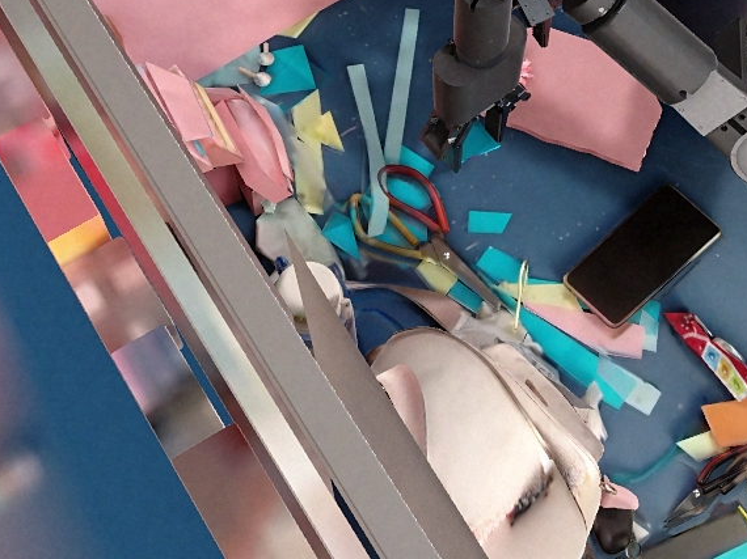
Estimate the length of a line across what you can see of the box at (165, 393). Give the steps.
Real span ≈ 6.0 cm
Endpoints: (140, 408), (195, 377)
Apparent span = sqrt((195 - 140)^2 + (408 - 377)^2) = 63 px
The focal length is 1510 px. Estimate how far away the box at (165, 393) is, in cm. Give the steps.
Distance from the camera = focal length * real span / apparent span = 1510 * 6.0 / 63 = 143.8 cm
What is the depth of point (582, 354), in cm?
152.8
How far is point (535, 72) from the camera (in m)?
1.67
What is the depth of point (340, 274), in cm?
157.7
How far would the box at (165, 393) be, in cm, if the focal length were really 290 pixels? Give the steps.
Distance from the camera = focal length * real span / apparent span = 290 * 6.0 / 63 = 27.6 cm
